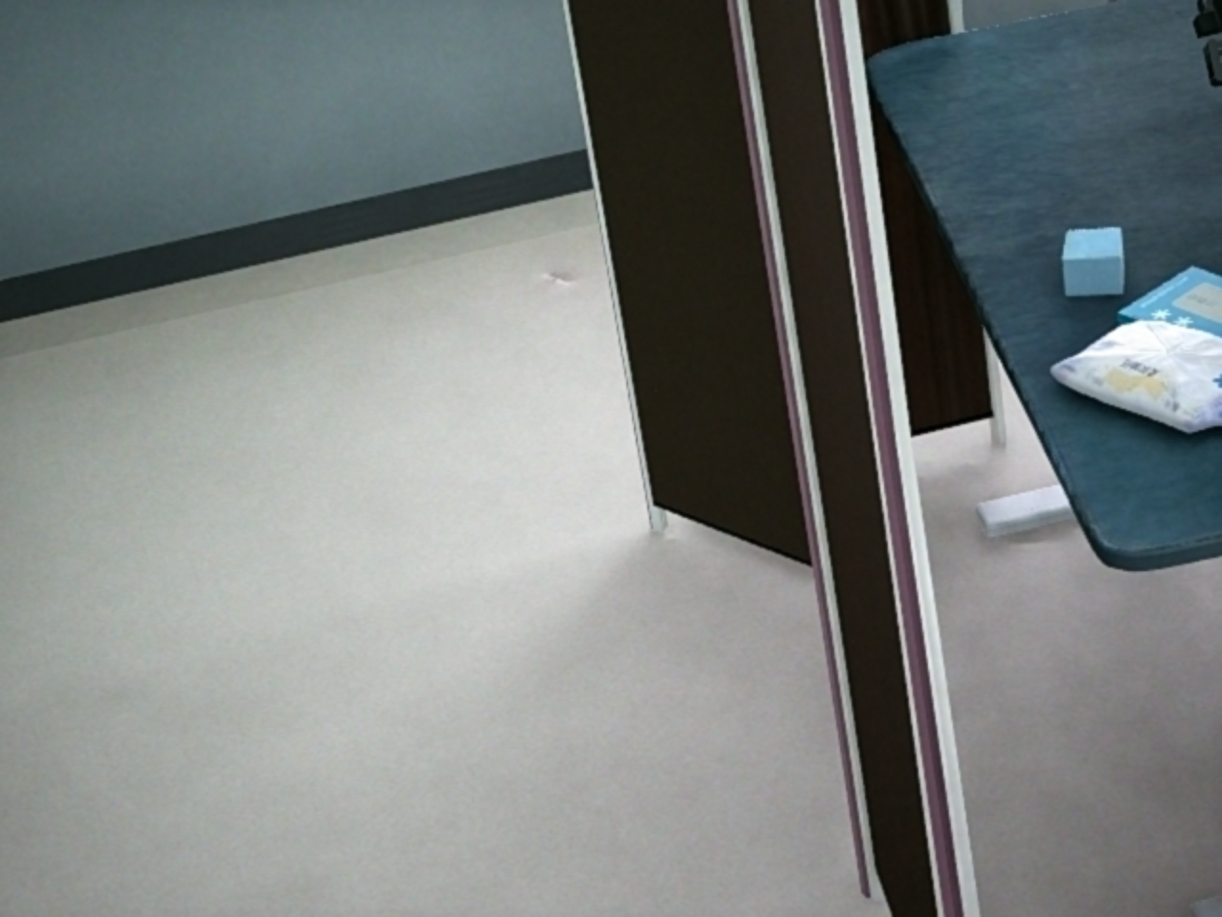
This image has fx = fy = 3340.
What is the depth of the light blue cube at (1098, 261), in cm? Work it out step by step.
Physical size ≈ 7.8 cm
Edge pixels: (1062, 264), (1124, 260)
Size in the image = √((1124 - 1062)² + (264 - 260)²) = 62 px
Distance = focal length · physical size / size in the image = 3340 · 7.8 / 62 = 420.2 cm
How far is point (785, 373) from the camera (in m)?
4.011
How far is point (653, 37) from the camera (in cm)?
467.8
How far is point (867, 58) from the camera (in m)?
4.932
